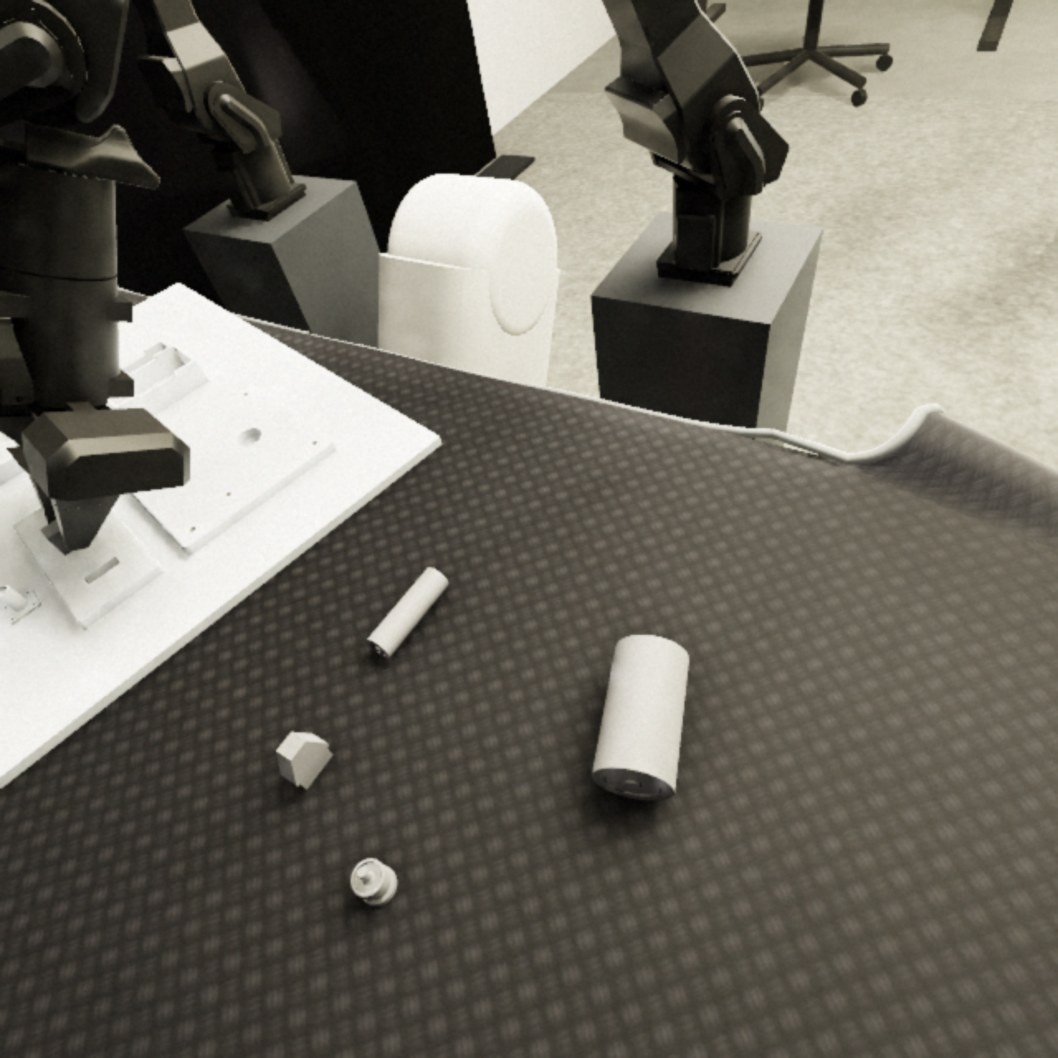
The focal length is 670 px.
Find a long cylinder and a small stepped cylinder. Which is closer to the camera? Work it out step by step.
Long cylinder: pixel (428, 586), depth ≈ 34.5 cm
Small stepped cylinder: pixel (377, 888), depth ≈ 25.4 cm
Comparison: 25.4 < 34.5
Closer to the camera: small stepped cylinder
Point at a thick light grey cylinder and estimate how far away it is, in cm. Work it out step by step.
Position in the image: (624, 746)
Edges: (630, 798), (659, 636)
Apparent size = √((659 − 630)² + (798 − 636)²) = 165 px
True size ≈ 6.6 cm
Depth = focal length × true size / apparent size = 670 × 6.6 / 165 = 26.8 cm
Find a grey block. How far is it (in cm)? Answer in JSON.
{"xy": [298, 754], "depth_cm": 28.4}
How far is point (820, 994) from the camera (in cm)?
22.5
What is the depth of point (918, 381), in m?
1.531
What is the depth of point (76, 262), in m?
0.317
